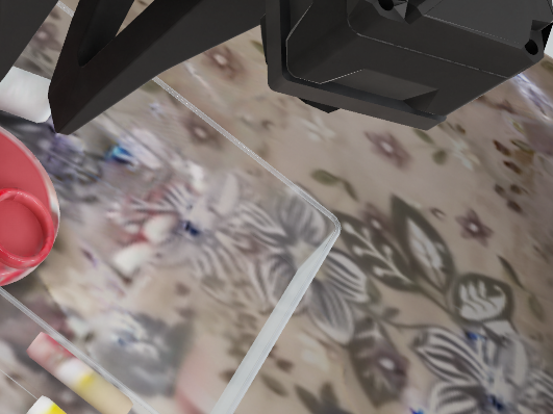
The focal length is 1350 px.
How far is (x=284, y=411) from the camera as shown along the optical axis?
31.1 cm

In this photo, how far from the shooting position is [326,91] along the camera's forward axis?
0.16 meters

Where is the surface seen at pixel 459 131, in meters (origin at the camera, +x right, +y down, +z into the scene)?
(0.056, -0.023, 0.422)

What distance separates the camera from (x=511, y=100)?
17.70 inches

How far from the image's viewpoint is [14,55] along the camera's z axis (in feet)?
0.82

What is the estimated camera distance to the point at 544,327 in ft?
1.25

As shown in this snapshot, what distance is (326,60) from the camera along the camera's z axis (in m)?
0.16

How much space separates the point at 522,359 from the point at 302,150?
0.08 meters

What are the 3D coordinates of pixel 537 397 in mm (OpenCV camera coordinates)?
(68, 50, 362)

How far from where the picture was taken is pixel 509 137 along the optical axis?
435 millimetres

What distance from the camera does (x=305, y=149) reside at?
1.232ft

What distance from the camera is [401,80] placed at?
162 millimetres

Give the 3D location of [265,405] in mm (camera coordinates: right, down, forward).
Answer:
(-3, 45, 309)
